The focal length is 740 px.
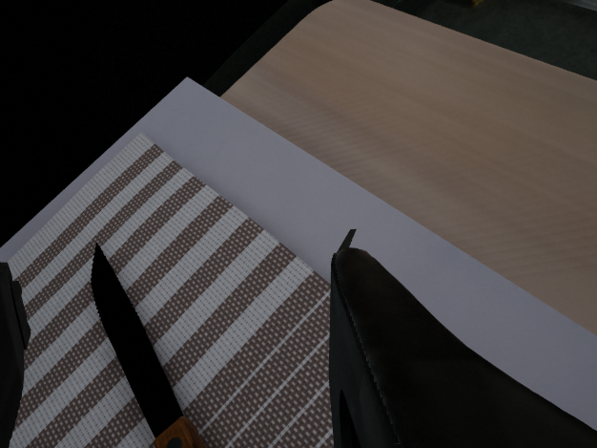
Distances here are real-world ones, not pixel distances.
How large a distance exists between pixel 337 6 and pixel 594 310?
236mm

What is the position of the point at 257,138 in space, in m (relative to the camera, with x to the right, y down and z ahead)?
(-0.019, -0.039, 0.337)

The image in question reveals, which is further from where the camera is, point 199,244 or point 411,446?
point 199,244

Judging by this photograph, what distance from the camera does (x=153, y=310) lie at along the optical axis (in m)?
0.30

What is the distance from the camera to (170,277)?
0.30m

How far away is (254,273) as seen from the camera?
28.3cm

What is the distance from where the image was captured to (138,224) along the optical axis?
32.9 centimetres

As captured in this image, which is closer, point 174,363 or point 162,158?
point 174,363

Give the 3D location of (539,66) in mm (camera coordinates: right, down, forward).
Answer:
(103, -68, 316)

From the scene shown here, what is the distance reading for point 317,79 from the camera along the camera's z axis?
37.8cm

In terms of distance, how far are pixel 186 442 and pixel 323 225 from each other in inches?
3.81

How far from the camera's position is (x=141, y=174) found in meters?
0.35

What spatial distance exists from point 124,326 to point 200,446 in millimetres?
70

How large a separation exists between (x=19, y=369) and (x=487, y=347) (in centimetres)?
16.6

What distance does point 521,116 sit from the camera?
0.30m

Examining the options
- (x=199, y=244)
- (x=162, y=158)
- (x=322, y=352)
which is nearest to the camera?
(x=322, y=352)

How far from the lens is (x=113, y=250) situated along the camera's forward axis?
0.33m
